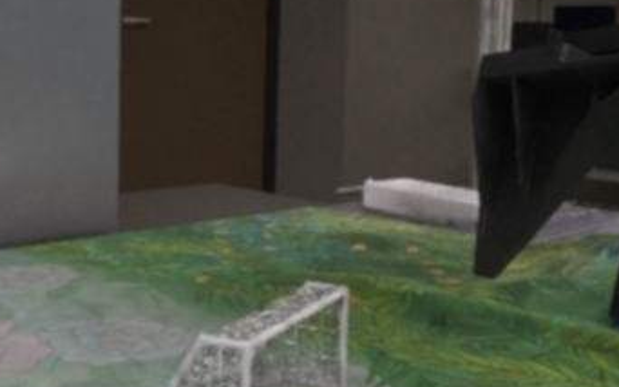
distance from camera to the white power strip at 457,207 (cm)? Leave out the unit.
102.8

I want to know how far the white power strip at 457,207 is from the spot at pixel 84,87. [cm] Leave out the unit.
40.2

Is the spot at pixel 44,264 further away from the camera than the spot at pixel 84,87?
No.

Give an estimate of the distance between the spot at pixel 489,85 and the spot at pixel 51,230. [cm] Leave out the unit.
63.5

